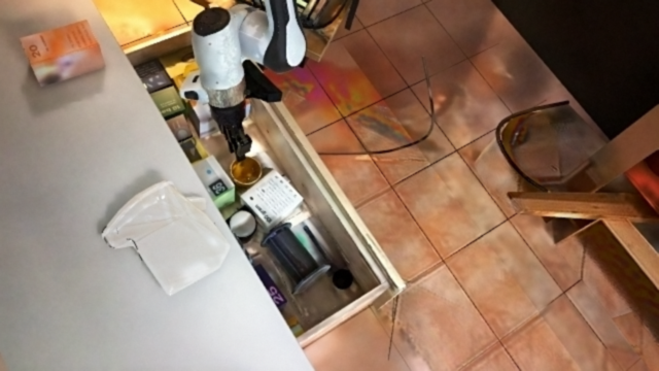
[request] So how far away from us is the tea box at column 56, row 65 in this picture? I need it in m. Return JSON.
[reply] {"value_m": 1.07}
[request] The white bag at column 175, row 253 or the coffee press at column 303, row 260: which one is farther away from the camera? Return JSON.
[reply] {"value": "coffee press"}
[request] Which of the surface at column 158, row 162 and the small black disc at column 344, row 280 is at the greater distance from the camera? Return JSON.
[reply] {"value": "small black disc at column 344, row 280"}
